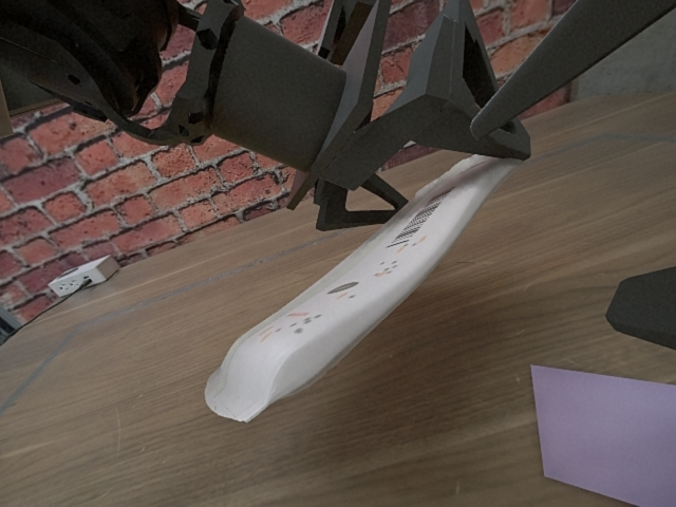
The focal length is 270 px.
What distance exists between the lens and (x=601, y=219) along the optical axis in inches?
13.43

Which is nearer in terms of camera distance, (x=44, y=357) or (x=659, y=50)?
(x=44, y=357)

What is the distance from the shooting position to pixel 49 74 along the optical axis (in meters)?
0.098

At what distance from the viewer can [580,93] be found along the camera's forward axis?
77.5 centimetres

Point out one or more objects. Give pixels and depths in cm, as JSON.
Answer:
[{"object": "white power strip", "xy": [101, 274], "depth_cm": 63.1}]

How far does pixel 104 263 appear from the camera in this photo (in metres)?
0.647

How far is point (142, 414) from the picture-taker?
0.267 meters

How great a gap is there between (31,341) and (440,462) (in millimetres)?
745

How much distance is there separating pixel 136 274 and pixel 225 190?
305 mm

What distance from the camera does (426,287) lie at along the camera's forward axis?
31.9 cm

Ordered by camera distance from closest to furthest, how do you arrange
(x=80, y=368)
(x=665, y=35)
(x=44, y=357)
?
(x=80, y=368) → (x=44, y=357) → (x=665, y=35)

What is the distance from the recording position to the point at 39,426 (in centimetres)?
28.8

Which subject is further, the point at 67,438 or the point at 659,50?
the point at 659,50

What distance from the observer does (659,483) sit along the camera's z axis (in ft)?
0.506

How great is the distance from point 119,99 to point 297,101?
0.277ft

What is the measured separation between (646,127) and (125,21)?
733 mm

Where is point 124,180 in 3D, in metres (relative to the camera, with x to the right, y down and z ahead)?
(-0.531, -0.182, 0.611)

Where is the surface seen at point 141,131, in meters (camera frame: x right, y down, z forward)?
(-0.094, -0.058, 0.119)
